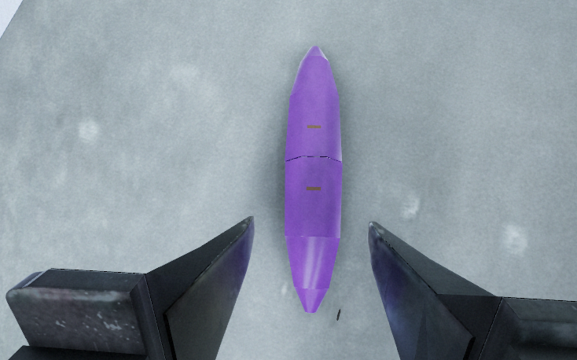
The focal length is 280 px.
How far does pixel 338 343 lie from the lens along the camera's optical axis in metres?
0.17

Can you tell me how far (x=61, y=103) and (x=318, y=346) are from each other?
0.25m

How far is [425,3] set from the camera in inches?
8.26

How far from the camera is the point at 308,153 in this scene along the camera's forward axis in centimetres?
15.5

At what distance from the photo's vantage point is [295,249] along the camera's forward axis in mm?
150

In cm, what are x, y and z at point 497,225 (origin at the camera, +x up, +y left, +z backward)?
(-2.8, -13.1, -17.4)

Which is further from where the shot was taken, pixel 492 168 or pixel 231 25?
pixel 231 25

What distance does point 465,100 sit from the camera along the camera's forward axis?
7.56 inches

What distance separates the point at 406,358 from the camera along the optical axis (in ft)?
0.29

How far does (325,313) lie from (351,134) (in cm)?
11.8

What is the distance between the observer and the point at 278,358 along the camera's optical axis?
0.17 meters

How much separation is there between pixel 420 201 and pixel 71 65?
28.0cm

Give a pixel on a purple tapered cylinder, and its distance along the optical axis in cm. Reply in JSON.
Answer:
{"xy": [307, 178], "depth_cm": 15.2}

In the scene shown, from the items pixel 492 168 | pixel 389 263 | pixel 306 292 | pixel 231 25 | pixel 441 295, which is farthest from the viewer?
pixel 231 25

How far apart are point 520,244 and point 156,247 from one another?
0.23m

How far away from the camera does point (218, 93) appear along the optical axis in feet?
0.67

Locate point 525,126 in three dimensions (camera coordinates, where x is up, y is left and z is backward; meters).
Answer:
(0.036, -0.159, -0.186)

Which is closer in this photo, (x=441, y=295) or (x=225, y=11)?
(x=441, y=295)
